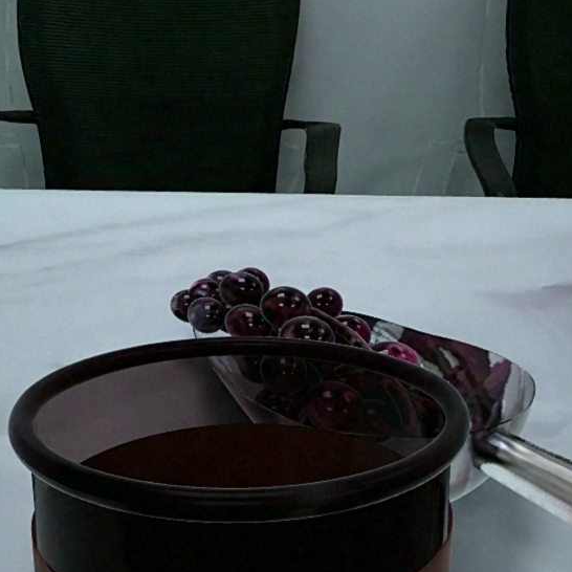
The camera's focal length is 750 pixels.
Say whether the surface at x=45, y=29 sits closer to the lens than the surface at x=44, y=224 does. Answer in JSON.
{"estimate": false}

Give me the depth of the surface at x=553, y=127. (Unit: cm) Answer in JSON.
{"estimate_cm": 115.5}

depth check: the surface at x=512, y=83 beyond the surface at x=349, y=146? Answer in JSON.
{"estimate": false}

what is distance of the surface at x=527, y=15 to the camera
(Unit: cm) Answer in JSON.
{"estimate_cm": 114.7}

